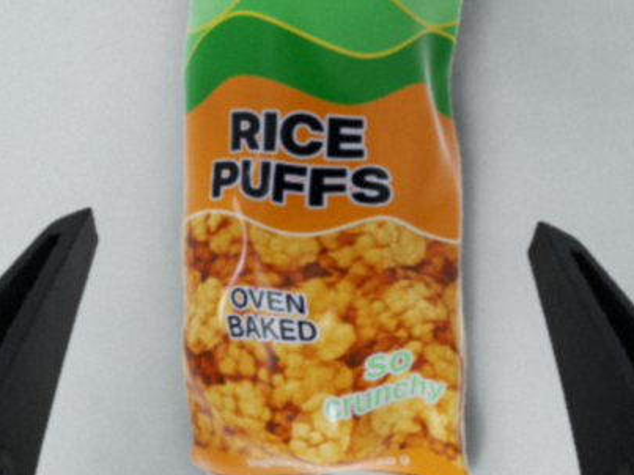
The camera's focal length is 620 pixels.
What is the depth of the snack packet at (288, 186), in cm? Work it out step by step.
Actual size ~ 7.9 cm
Endpoints: (185, 184), (460, 190)
Size in the image = sqrt((460 - 185)**2 + (190 - 184)**2) = 275 px
Depth = focal length * actual size / size in the image = 620 * 7.9 / 275 = 17.8 cm
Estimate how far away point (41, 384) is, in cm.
9.8
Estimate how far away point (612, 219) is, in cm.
18.8
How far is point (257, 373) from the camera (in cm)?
17.3
